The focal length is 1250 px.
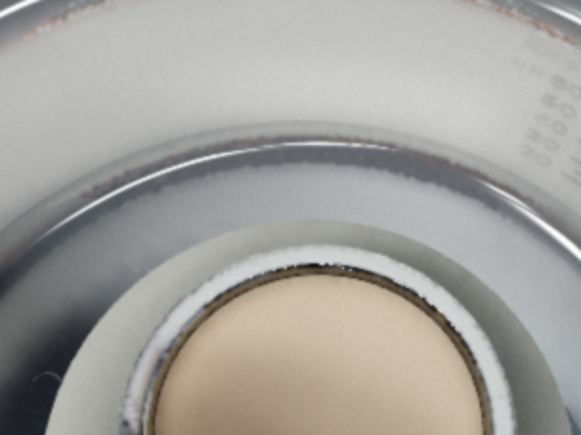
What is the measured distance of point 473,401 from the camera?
5.44 inches

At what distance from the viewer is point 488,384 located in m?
0.138

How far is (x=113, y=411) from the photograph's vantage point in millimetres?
163

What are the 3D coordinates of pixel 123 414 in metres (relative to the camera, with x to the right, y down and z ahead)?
(-0.018, 0.022, 0.138)

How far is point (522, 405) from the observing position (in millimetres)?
164

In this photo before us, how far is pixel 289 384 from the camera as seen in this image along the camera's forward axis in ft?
0.447

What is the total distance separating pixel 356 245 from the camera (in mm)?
172

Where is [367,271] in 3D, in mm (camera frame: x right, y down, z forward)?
(9, 6, 143)

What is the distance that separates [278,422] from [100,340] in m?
0.041

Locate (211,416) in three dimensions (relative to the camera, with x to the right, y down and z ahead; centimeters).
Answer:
(-0.9, 2.2, 13.6)

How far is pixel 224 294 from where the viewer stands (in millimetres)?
142

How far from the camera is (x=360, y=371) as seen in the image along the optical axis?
137 millimetres

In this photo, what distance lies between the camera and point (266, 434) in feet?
0.441
